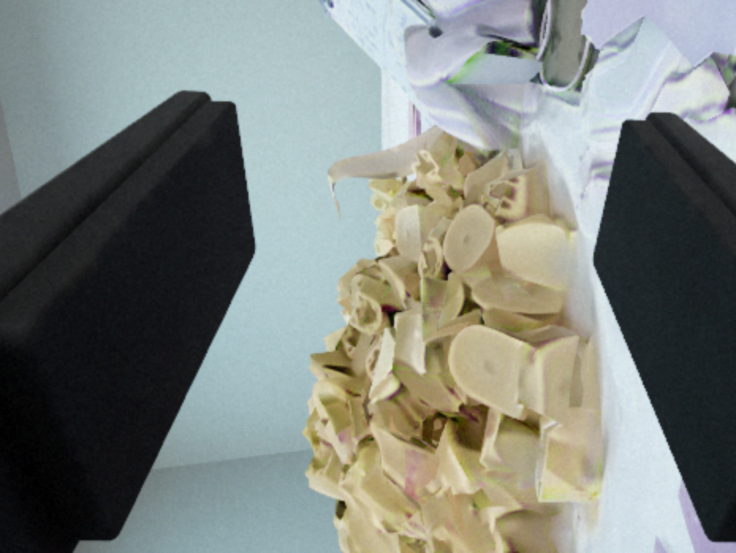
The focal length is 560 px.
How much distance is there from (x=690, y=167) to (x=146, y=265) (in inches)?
2.08

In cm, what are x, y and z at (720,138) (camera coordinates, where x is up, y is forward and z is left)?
(4.5, 16.1, -11.5)

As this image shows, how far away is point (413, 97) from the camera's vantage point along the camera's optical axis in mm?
598

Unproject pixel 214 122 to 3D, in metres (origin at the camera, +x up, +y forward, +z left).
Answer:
(0.018, 0.064, 0.016)

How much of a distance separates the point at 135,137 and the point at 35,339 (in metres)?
0.027

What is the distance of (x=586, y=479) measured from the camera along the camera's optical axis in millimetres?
292

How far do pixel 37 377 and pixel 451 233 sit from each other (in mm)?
342

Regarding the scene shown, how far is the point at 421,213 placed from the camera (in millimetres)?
420

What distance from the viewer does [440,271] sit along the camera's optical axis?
0.383 metres

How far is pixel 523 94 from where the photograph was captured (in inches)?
13.82

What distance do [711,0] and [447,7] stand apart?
0.227 m

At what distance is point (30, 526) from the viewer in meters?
0.046

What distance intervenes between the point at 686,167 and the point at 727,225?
12mm

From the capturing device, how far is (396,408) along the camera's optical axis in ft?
1.317

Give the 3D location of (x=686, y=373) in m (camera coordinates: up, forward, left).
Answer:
(-0.009, 0.049, -0.030)

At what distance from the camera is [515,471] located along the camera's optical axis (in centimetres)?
34.1

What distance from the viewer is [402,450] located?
1.201 feet
